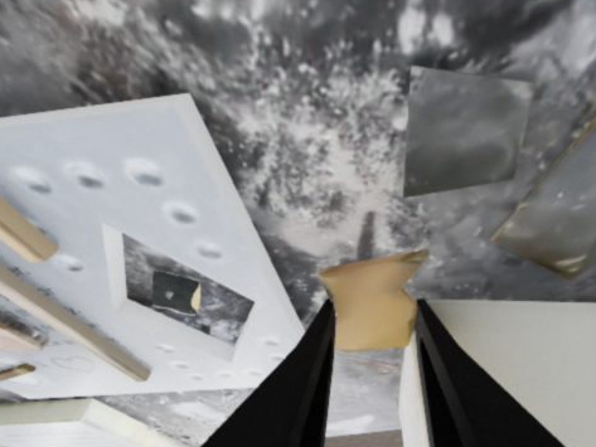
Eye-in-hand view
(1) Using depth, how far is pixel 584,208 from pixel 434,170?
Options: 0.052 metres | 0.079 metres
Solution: 0.079 metres
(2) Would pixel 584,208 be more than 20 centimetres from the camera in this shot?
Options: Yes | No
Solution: No
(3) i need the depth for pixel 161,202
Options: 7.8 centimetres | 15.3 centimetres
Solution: 15.3 centimetres
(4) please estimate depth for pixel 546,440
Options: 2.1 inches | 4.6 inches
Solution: 2.1 inches
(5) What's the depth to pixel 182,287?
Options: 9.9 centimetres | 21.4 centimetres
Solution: 21.4 centimetres
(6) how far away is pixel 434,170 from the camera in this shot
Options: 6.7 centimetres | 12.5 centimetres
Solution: 12.5 centimetres
